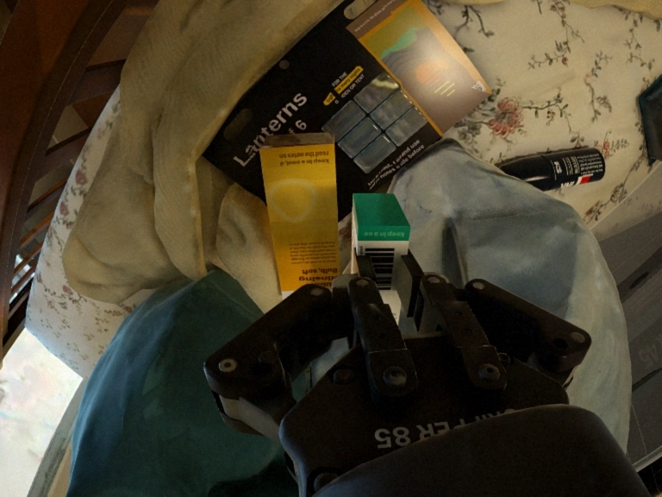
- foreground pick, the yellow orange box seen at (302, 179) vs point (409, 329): The yellow orange box seen at (302, 179)
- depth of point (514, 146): 9.7 inches
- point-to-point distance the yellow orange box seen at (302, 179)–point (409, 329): 5.9 inches
